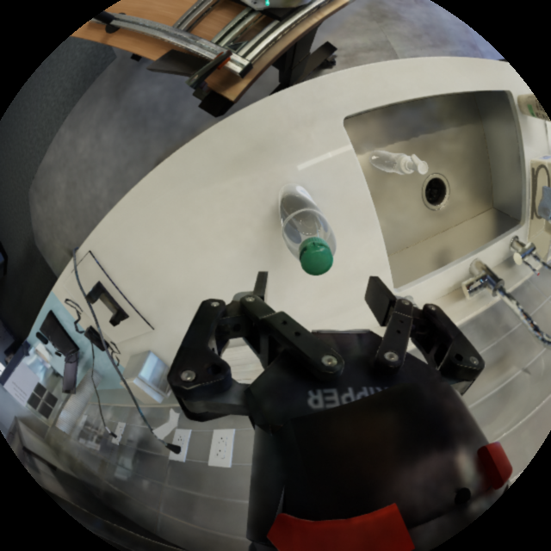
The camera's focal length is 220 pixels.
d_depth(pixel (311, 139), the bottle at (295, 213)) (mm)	105
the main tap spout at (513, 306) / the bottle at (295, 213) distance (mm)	541
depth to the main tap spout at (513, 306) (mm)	276
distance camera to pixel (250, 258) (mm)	437
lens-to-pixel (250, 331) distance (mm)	117
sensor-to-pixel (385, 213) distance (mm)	538
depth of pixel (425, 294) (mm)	480
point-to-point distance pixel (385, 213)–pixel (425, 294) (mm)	250
